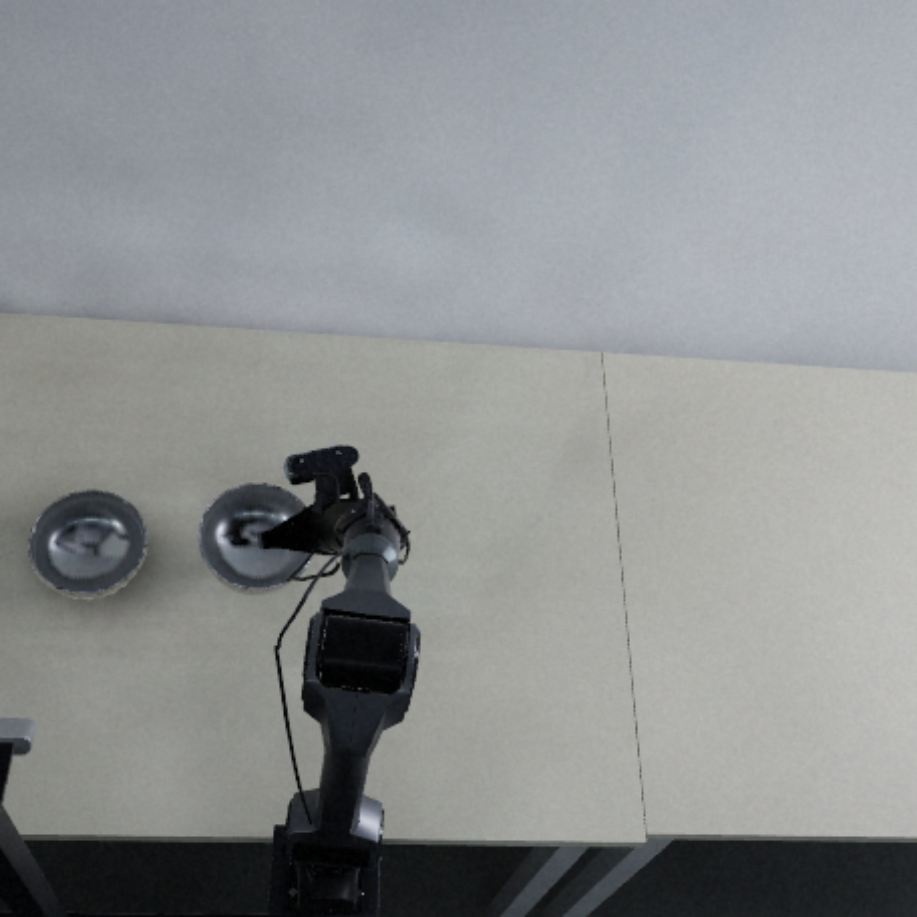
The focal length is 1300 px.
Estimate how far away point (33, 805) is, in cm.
145.1
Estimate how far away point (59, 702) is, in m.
1.51
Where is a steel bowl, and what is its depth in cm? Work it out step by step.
Position in the image: (97, 533)
Edge pixels: (28, 544), (146, 544)
Apparent size = 146 - 28 = 118 px
True size ≈ 13.7 cm
Depth = focal length · true size / apparent size = 1300 · 13.7 / 118 = 150.9 cm
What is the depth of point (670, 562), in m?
1.73
